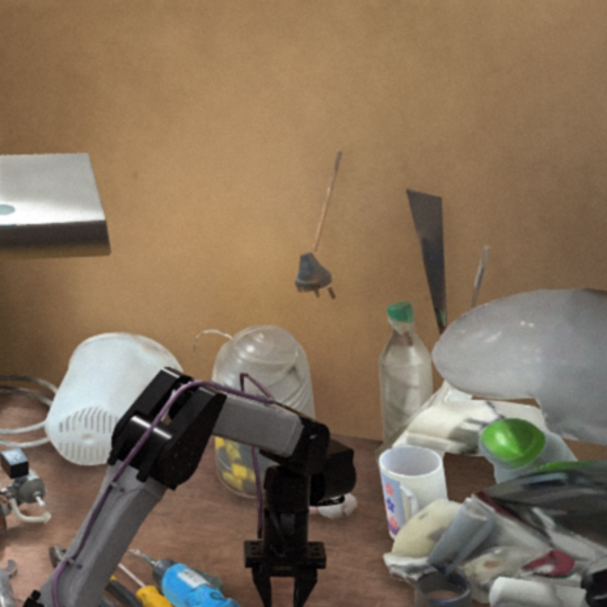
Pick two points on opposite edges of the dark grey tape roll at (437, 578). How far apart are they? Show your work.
Actual size ≈ 7.4 cm
Edges: (414, 594), (471, 594)
Apparent size = 471 - 414 = 57 px
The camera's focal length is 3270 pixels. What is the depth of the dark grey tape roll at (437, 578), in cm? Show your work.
Distance = focal length · actual size / apparent size = 3270 · 7.4 / 57 = 424.5 cm
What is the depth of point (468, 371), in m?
4.420
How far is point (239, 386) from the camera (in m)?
4.393
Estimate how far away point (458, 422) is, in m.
4.383
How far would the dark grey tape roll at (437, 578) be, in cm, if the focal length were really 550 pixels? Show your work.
Distance = focal length · actual size / apparent size = 550 · 7.4 / 57 = 71.4 cm
